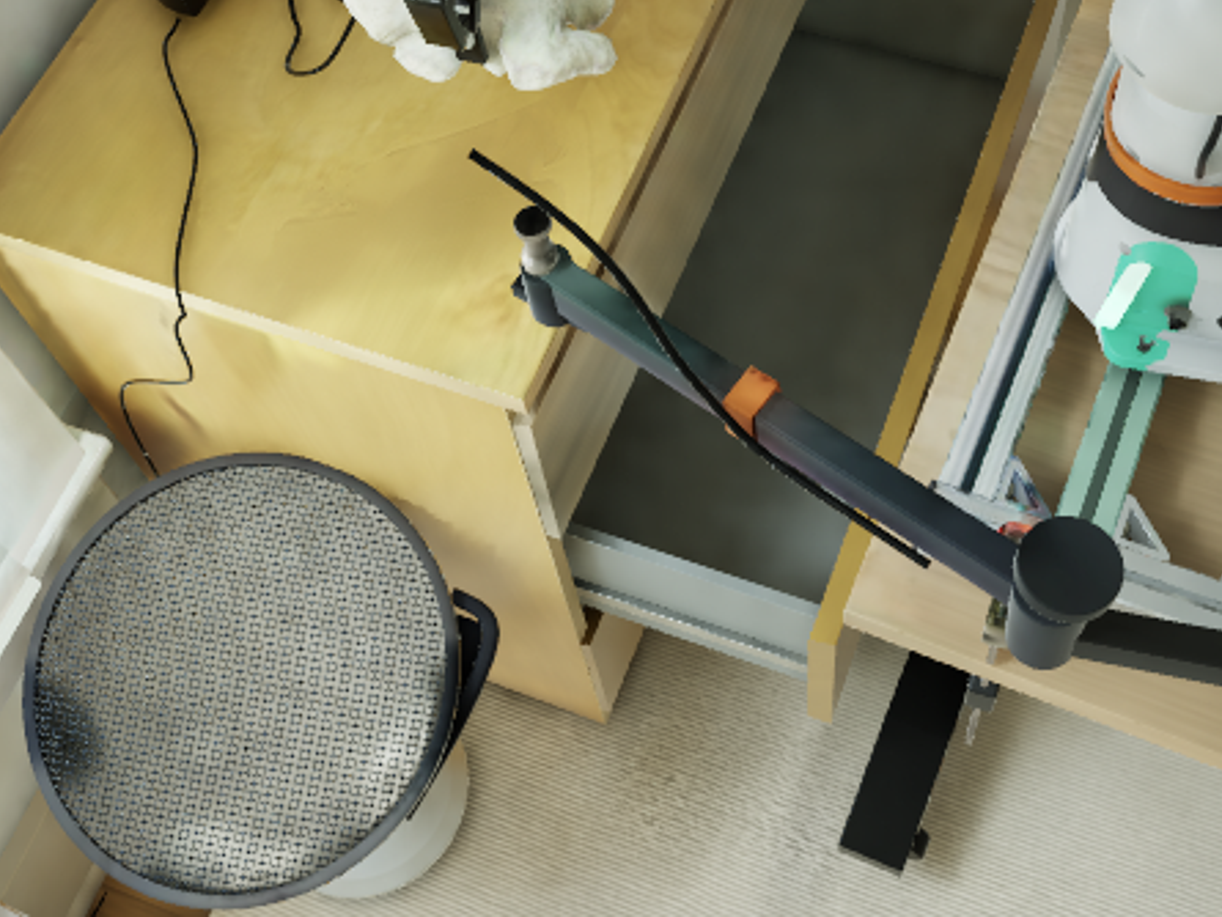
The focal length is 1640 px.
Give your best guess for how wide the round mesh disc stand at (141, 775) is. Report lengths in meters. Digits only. 0.39
